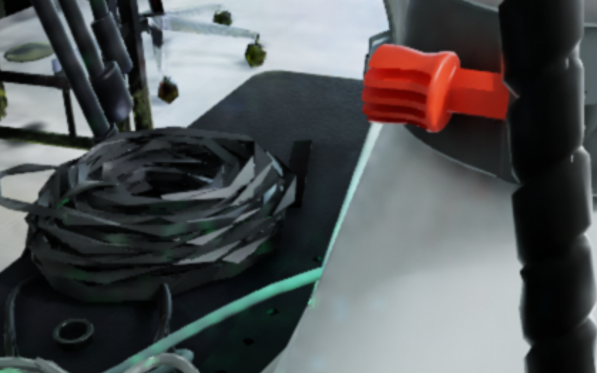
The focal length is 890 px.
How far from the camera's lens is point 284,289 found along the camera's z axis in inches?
14.87

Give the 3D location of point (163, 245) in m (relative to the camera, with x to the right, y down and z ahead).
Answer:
(-0.069, 0.030, 0.448)

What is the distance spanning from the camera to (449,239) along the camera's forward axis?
0.233 meters

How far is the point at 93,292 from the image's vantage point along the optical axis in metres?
0.459

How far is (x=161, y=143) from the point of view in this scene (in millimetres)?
538

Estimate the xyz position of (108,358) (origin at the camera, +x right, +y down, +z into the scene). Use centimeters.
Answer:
(-9.3, 8.4, 42.5)

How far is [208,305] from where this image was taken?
18.17 inches

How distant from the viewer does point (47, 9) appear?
53.9 centimetres

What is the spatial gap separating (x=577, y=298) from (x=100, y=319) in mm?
344

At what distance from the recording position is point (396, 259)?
238 millimetres

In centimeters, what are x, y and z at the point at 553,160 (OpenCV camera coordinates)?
(3.7, -0.4, 14.2)

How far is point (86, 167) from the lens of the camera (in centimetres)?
51.4

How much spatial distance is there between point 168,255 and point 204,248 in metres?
0.019

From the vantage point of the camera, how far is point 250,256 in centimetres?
48.7

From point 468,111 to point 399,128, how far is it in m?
0.043
